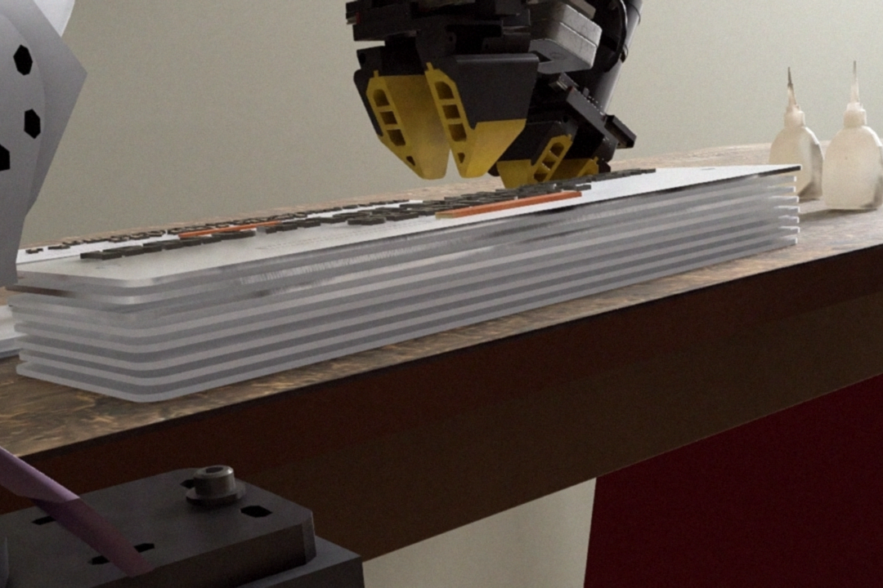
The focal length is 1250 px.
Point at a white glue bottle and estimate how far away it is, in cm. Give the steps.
Position in the image: (853, 175)
Edge pixels: (854, 111), (854, 208)
Size in pixels = 208 - 111 = 97 px
Actual size ≈ 7.5 cm
Distance = focal length · actual size / size in pixels = 1250 · 7.5 / 97 = 96.6 cm
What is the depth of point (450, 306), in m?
0.594
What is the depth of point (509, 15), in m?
0.630
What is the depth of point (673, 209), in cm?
70.1
